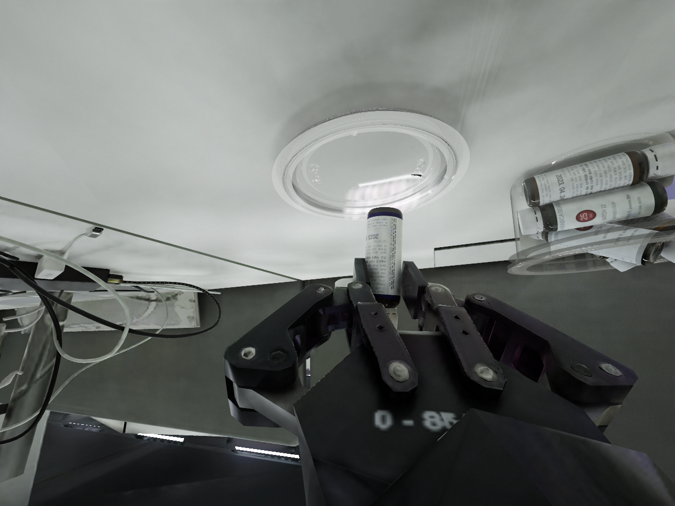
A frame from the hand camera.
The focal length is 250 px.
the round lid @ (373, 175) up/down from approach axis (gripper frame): Up 6 cm.
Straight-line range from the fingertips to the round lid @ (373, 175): 7 cm.
